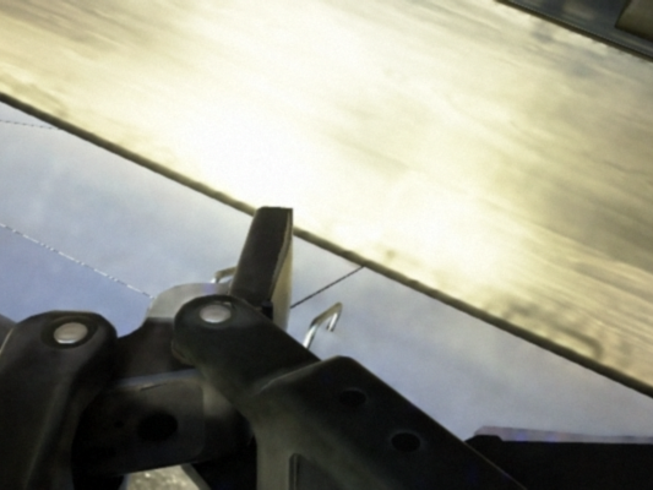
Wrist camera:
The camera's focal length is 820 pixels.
> Tell me: the spot at pixel (12, 361) or the spot at pixel (401, 98), which is nearer the camera?
spot at pixel (12, 361)
> What's the depth to the spot at pixel (192, 366)? Answer in inches.
4.4
> Estimate the distance from the camera to the spot at pixel (357, 257). Answer in inches.
48.4
> How far is it from the spot at pixel (431, 103) over to the spot at pixel (12, 361)? Answer in inches.
44.4
> What's the depth to the spot at pixel (431, 103)? Answer in inches.
46.9
> The spot at pixel (538, 358) is how far from the spot at pixel (357, 257)? Answer in inches.
13.3
> Which is the far one, the spot at pixel (227, 446) or the spot at pixel (538, 358)?
spot at pixel (538, 358)
> Distance, the spot at pixel (227, 446) to the spot at pixel (192, 366)? Answer in inches.
0.6
